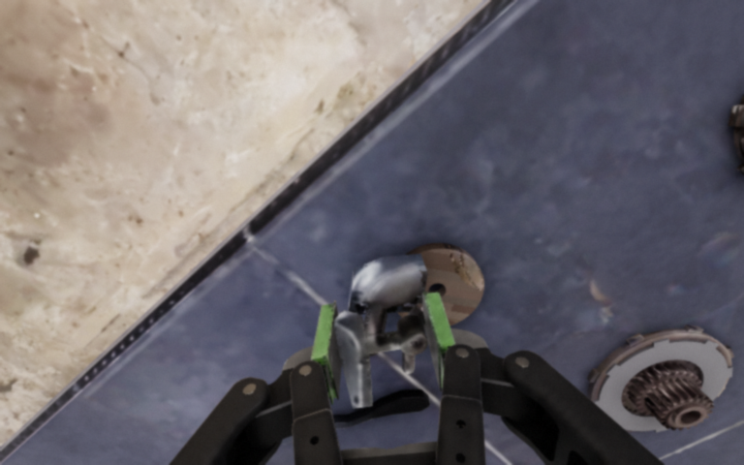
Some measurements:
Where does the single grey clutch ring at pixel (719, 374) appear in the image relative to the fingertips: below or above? Below
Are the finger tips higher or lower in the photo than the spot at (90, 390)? Higher
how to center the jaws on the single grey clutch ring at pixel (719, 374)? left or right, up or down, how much Right by 27.4 cm, then down by 10.4 cm
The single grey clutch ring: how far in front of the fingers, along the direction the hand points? About 5.5 cm
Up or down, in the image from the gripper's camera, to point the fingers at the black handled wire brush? Down
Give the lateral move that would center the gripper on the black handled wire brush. Right by 1.6 cm
